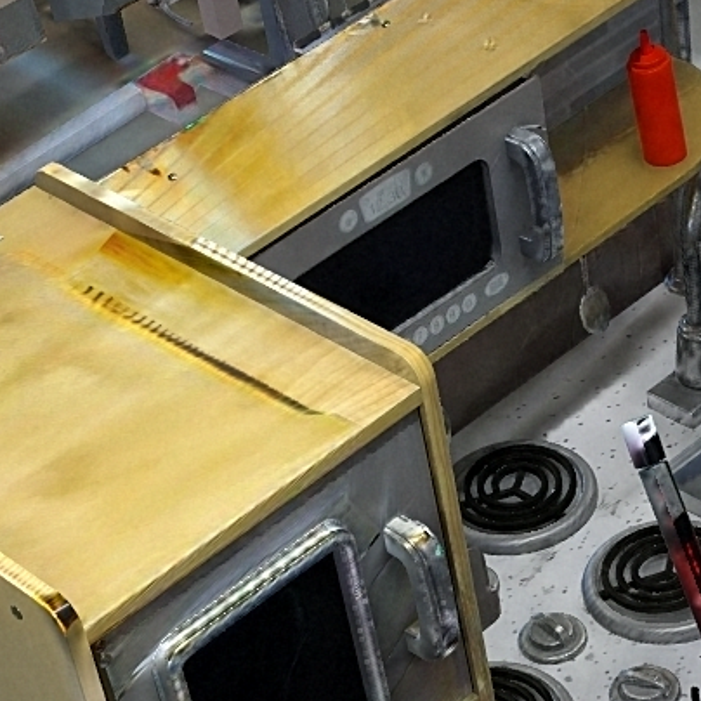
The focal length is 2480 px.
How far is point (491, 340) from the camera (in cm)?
211.0
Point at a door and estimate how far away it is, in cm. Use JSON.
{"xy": [302, 644], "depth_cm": 148.9}
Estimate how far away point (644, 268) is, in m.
2.213
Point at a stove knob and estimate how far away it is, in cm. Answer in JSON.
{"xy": [642, 686], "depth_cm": 184.4}
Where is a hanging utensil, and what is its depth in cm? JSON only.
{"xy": [599, 314], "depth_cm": 209.7}
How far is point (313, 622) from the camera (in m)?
1.487
